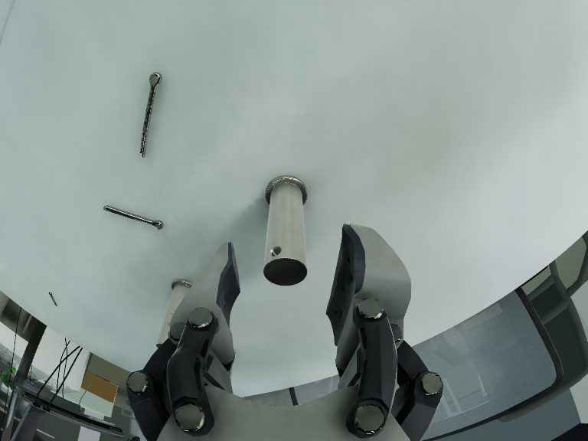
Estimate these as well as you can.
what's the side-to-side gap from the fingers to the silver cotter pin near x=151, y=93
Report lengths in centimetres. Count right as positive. -7.2
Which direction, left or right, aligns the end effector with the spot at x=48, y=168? left
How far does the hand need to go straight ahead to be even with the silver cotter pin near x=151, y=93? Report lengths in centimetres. 4.4
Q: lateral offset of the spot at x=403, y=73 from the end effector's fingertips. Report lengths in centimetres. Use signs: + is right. +6.4
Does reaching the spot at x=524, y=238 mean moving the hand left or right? right
